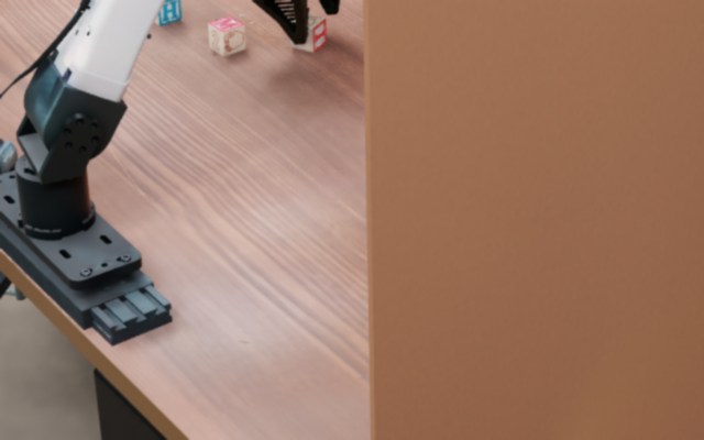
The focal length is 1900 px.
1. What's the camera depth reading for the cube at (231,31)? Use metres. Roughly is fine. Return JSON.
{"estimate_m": 2.0}
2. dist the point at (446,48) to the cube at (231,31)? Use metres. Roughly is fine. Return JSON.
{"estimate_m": 0.9}
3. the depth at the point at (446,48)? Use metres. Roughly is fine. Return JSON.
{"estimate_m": 1.1}
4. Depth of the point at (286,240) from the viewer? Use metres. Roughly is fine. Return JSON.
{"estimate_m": 1.7}
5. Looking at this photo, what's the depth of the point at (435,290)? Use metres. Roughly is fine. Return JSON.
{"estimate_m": 1.2}
